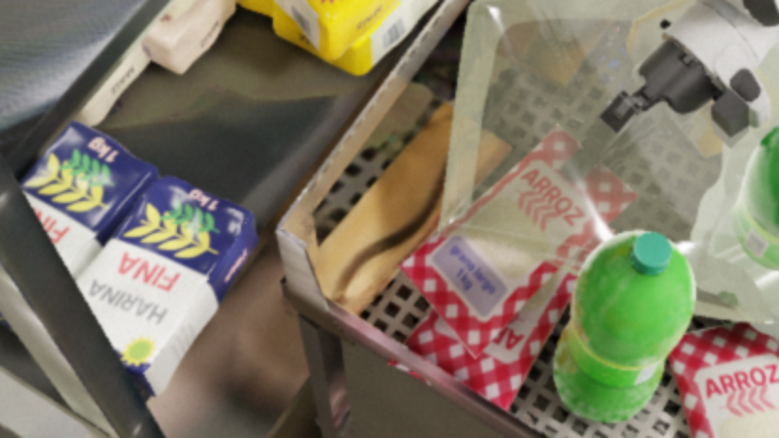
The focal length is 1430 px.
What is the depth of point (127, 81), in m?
1.361
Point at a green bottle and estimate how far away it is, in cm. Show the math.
Position in the image: (629, 322)
Endpoints: (570, 309), (677, 345)
Size in the image = √((677 - 570)² + (345 - 309)²) = 113 px
True size ≈ 9.4 cm
Distance = focal length × true size / size in the image = 1430 × 9.4 / 113 = 119.0 cm
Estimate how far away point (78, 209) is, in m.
1.249
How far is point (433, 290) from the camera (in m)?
1.386
